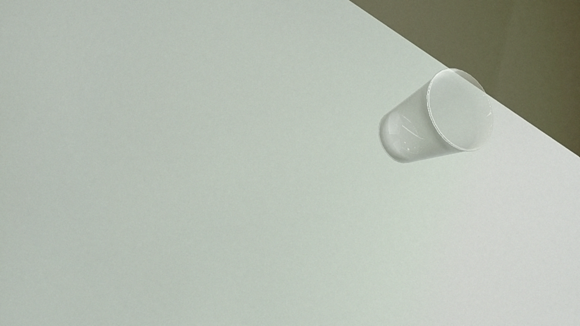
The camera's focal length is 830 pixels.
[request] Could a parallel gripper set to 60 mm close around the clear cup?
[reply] Nope.
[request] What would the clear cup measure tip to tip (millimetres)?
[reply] 128 mm.
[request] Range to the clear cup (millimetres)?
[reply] 972 mm.
